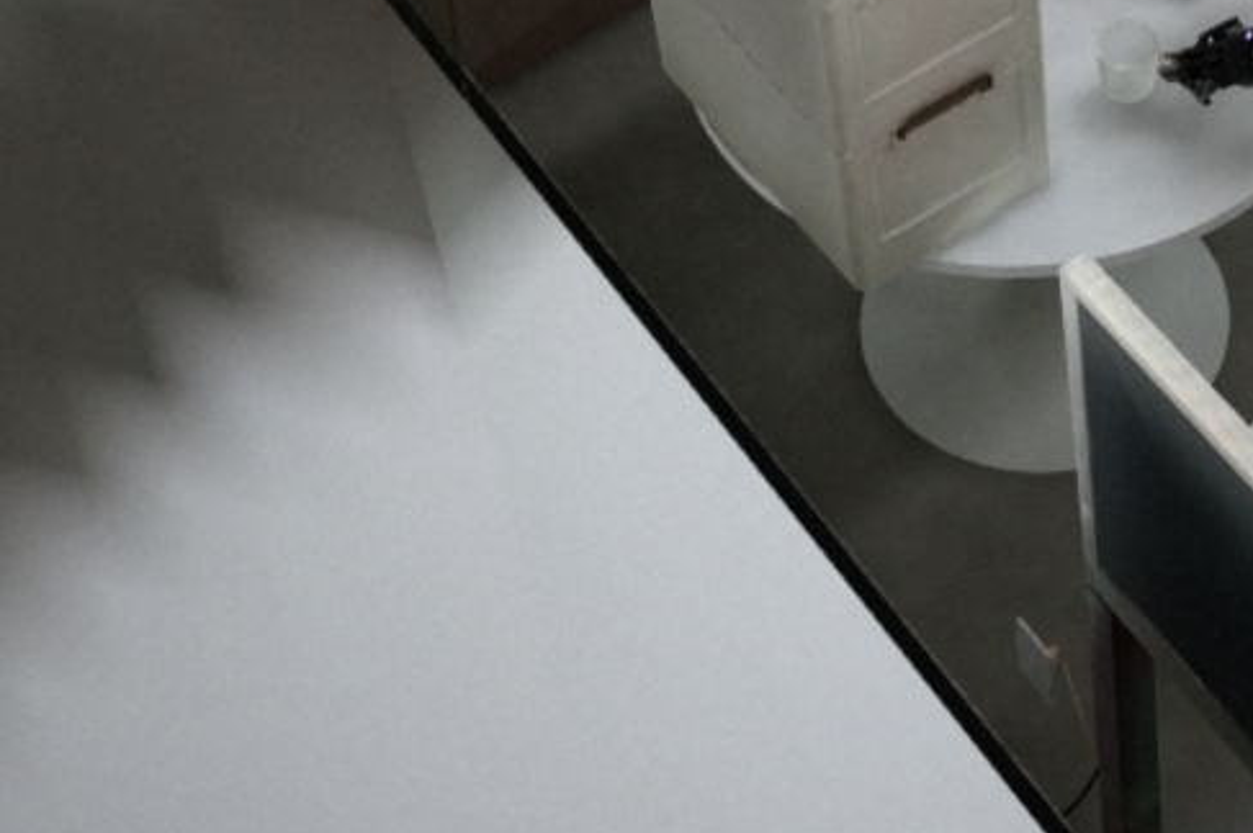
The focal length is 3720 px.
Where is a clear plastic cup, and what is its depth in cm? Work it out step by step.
Location: (1128, 50)
Edges: (1098, 28), (1152, 82)
Size in the image = sqrt((1152 - 1098)^2 + (82 - 28)^2) = 76 px
Physical size ≈ 9.5 cm
Depth = focal length * physical size / size in the image = 3720 * 9.5 / 76 = 465.0 cm
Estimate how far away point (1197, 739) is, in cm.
498.5
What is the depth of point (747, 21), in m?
4.439
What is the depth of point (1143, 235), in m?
4.610
